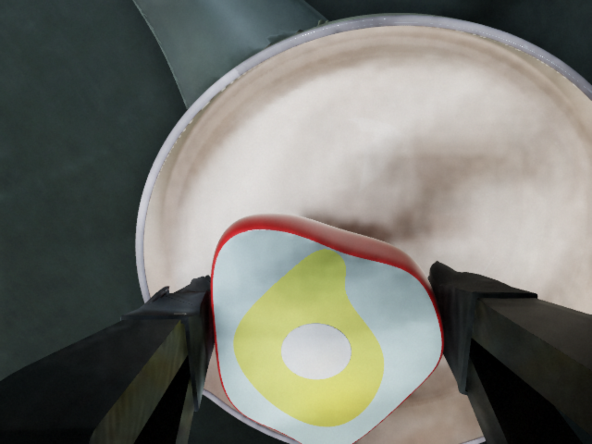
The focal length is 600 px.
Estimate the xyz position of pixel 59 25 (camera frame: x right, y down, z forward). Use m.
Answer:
(-0.056, -0.047, 0.143)

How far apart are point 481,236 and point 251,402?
0.077 m

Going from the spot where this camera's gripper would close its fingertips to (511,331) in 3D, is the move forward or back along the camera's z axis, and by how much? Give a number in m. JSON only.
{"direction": "back", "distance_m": 0.043}

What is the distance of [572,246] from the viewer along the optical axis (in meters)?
0.158

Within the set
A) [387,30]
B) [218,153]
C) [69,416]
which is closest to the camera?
[69,416]

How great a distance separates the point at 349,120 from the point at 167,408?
82mm

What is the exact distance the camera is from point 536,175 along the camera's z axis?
0.156 m

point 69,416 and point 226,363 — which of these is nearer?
point 69,416

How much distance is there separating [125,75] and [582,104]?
0.347 feet

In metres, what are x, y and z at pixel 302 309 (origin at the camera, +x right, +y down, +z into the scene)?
(0.002, 0.019, 0.130)

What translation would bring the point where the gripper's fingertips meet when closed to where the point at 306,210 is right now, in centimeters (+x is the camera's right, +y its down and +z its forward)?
(-0.4, -1.9, 1.8)

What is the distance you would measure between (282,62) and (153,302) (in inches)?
2.43

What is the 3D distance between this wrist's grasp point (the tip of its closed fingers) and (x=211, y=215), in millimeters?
38

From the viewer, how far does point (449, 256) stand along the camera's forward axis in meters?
0.171

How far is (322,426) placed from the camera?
0.477ft

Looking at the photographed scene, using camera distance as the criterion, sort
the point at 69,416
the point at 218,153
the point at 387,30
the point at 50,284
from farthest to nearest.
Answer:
the point at 50,284 → the point at 218,153 → the point at 387,30 → the point at 69,416

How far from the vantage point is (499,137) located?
6.04 inches

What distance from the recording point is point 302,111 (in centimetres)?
15.3

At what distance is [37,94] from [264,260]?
0.075 metres

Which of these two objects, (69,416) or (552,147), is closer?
(69,416)

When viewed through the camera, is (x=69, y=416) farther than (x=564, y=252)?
No

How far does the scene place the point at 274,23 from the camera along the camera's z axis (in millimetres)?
121

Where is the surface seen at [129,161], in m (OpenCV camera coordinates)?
(-0.044, -0.016, 0.161)

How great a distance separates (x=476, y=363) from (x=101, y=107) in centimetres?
10.8

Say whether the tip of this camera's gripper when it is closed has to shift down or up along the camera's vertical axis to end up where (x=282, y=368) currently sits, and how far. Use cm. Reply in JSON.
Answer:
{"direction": "down", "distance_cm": 1.8}

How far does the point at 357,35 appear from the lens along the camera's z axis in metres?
0.136

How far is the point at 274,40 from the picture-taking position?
0.400 ft
